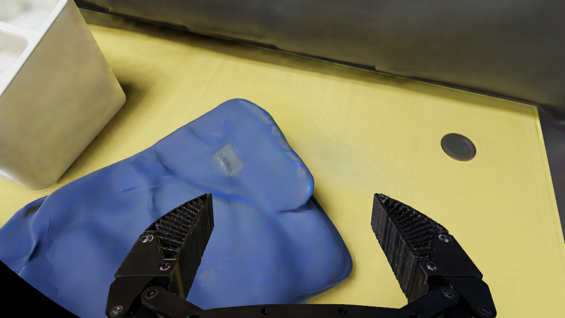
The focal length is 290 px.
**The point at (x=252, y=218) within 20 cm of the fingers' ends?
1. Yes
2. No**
1

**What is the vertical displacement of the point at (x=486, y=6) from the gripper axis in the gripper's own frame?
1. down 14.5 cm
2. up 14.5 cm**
2

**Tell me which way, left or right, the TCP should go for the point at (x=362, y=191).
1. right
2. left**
1

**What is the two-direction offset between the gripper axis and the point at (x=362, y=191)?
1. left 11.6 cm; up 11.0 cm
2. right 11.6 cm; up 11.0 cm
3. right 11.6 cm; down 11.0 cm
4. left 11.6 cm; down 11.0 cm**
3

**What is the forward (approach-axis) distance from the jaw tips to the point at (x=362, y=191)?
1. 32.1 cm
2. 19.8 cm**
2

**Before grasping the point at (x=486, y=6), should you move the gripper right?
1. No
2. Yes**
2

